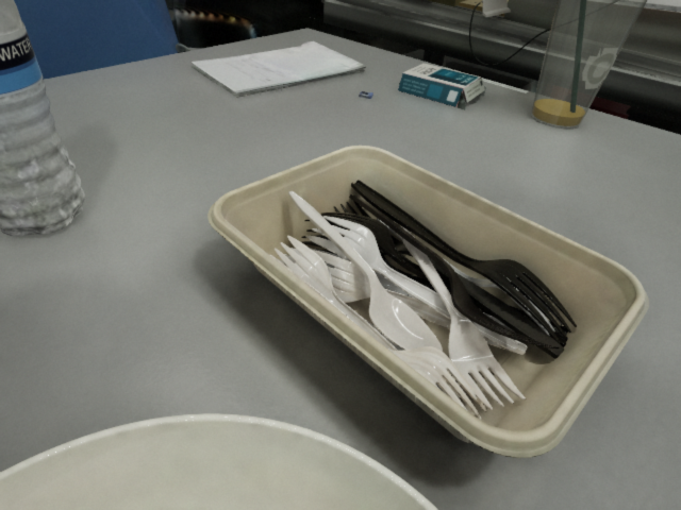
### Measure the white plastic spoon at pixel (414, 328) to the teal white box at pixel (424, 75), straight line. Tell me briefly.
approx 42.9 centimeters

### Which one is farther, camera-wise: the black plastic fork at pixel (496, 271) or the white folded paper at pixel (265, 78)? Answer in a sentence.
The more distant is the white folded paper.

### From the camera's viewpoint, is the white plastic spoon at pixel (414, 328) closer in than the teal white box at pixel (424, 75)? Return a boolean.
True

### What depth would a depth sensor at the camera report for point (309, 294)? Answer in a sentence.
That's 21.3 centimeters.

### I want to know how far the clear plastic cup at pixel (561, 82) is from the black plastic fork at pixel (496, 271). Tell me briefly.
Around 35.0 centimeters, point to point.

### From the camera's point of view, is the white plastic fork at pixel (461, 336) or the clear plastic cup at pixel (561, 82) farther away? Answer in a sentence.
The clear plastic cup is more distant.

